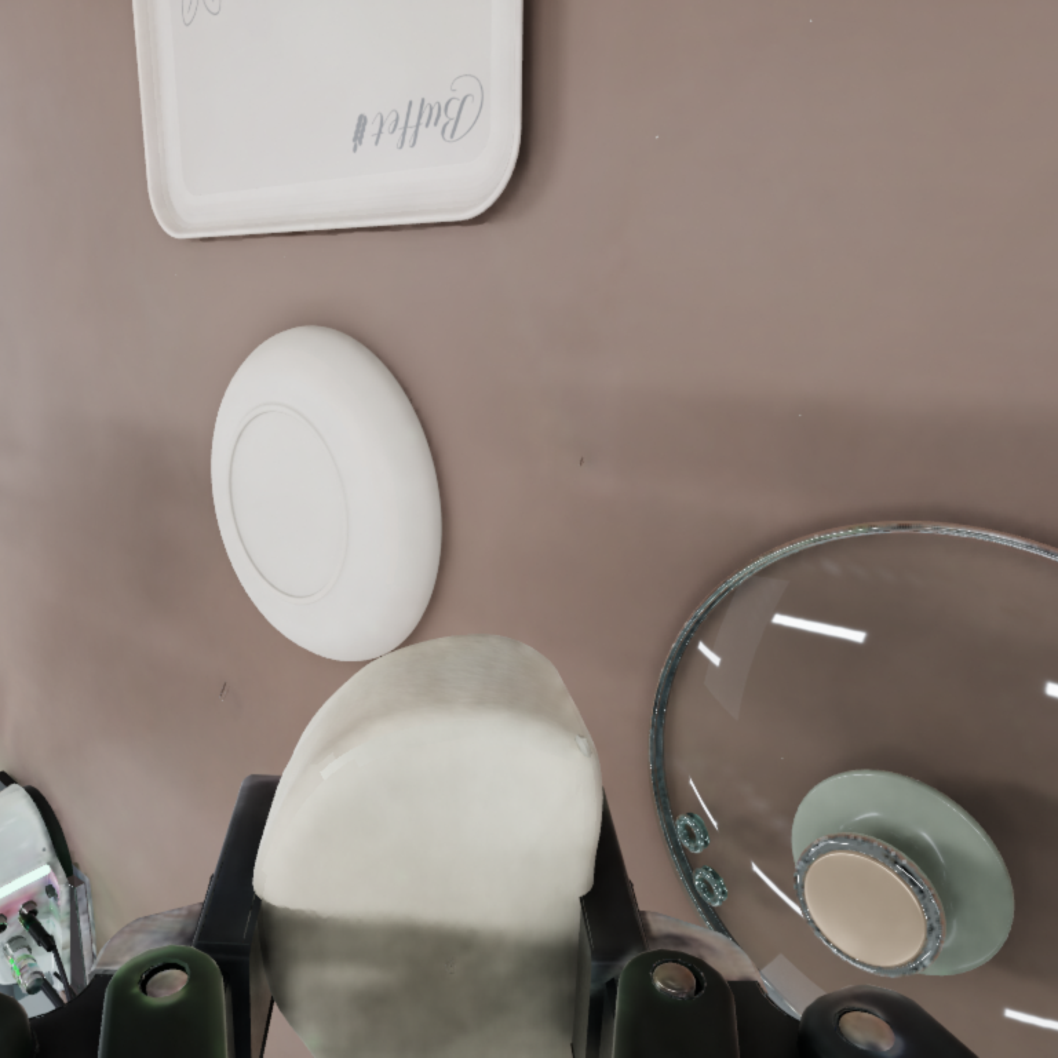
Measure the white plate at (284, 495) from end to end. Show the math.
Physical size ≈ 18.9 cm
Edges: (285, 330), (367, 659)
Apparent size = √((367 − 285)² + (659 − 330)²) = 339 px
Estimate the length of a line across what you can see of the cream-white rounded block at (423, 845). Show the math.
Physical size ≈ 4.0 cm
Edges: (259, 845), (597, 845)
Apparent size = 597 − 259 = 338 px
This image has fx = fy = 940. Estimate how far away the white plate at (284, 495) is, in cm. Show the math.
Depth = focal length × physical size ÷ apparent size = 940 × 18.9 ÷ 339 = 52.4 cm
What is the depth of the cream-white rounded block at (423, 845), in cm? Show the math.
Depth = focal length × physical size ÷ apparent size = 940 × 4.0 ÷ 338 = 11.1 cm
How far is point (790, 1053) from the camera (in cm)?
9.6
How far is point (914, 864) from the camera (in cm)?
28.6
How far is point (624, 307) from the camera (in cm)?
38.6
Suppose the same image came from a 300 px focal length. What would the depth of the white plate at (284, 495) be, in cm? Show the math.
Depth = focal length × physical size ÷ apparent size = 300 × 18.9 ÷ 339 = 16.7 cm
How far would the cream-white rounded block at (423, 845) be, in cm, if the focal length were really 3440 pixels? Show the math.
Depth = focal length × physical size ÷ apparent size = 3440 × 4.0 ÷ 338 = 40.7 cm
